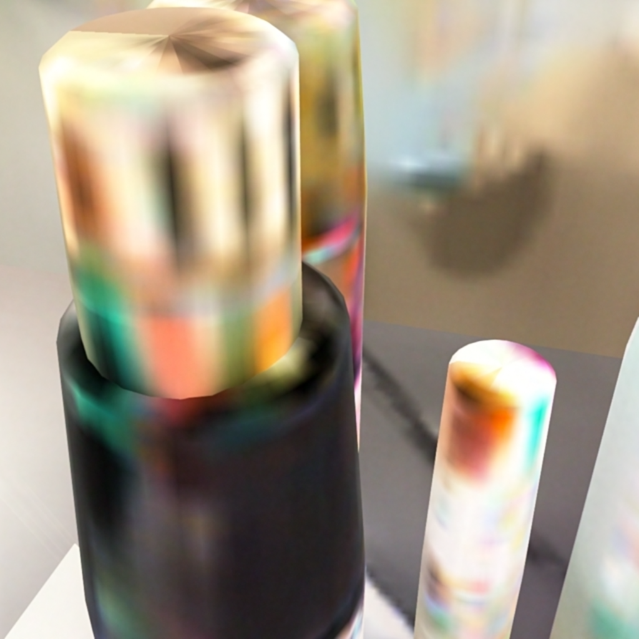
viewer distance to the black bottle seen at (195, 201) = 0.111 metres
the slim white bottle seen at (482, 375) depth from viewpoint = 0.145 metres
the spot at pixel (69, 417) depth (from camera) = 0.142 metres
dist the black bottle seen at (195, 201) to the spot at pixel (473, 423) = 0.063 metres
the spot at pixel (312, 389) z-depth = 0.135 metres
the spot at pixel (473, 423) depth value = 0.145 metres
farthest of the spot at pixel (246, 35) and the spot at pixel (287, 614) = the spot at pixel (287, 614)
